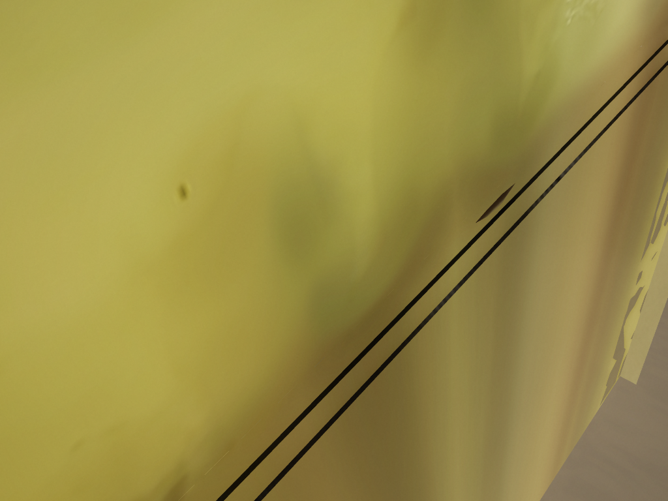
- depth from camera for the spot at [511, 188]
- 384 mm
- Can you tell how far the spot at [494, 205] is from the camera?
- 373 mm
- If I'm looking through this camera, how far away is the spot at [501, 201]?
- 380 mm
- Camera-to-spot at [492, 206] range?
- 372 mm
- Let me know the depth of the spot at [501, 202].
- 382 mm
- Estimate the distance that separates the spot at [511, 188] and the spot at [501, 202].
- 12 mm
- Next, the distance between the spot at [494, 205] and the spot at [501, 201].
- 10 mm
